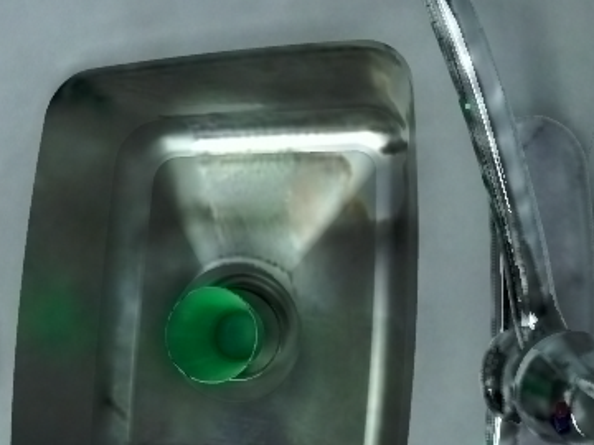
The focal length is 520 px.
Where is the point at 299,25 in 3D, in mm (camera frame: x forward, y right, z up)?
(319, 4, 126)

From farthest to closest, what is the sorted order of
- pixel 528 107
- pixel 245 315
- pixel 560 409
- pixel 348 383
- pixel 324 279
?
pixel 245 315 > pixel 324 279 > pixel 348 383 > pixel 528 107 > pixel 560 409

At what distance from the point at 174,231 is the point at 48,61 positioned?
0.19 m

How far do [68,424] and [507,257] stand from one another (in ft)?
1.15

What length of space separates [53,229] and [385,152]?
26.8cm

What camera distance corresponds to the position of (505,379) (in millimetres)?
231

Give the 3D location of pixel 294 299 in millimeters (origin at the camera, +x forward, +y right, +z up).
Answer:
(452, -2, -66)

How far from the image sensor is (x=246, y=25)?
1.073 ft

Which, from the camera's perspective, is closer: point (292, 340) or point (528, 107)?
point (528, 107)

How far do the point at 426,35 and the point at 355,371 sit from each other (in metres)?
0.25

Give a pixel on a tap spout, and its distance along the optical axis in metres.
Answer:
(517, 246), 0.194 metres

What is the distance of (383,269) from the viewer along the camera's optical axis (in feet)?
1.33

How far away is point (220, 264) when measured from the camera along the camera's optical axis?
0.47 m

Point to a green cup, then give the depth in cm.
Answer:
[225, 320], 48.7 cm

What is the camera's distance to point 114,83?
0.37 metres

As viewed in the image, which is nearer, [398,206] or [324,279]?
[398,206]

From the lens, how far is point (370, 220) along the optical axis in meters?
0.42

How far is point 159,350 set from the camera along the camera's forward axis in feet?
1.49

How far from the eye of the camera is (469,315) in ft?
0.88
